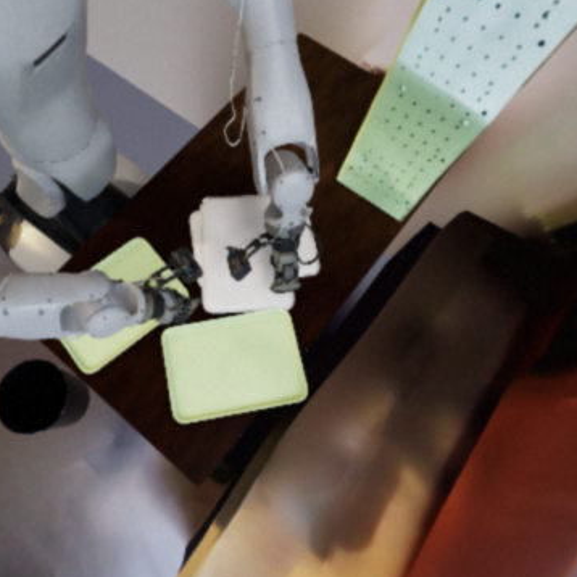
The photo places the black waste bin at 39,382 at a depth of 134.3 cm.
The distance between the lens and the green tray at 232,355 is 83.6 cm.
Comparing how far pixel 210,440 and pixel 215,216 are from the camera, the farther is pixel 215,216.
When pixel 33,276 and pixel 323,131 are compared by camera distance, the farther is pixel 323,131.
